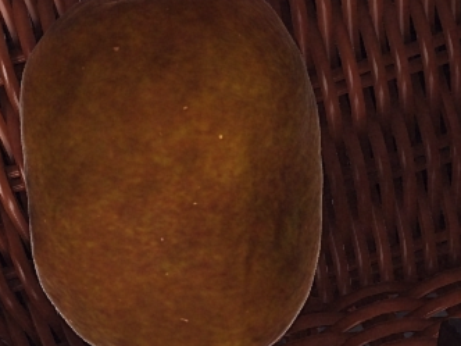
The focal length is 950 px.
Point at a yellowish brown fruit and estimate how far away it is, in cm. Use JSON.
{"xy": [109, 106], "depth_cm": 15.1}
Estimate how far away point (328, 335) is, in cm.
21.0
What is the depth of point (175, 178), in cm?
15.4
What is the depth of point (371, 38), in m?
0.195
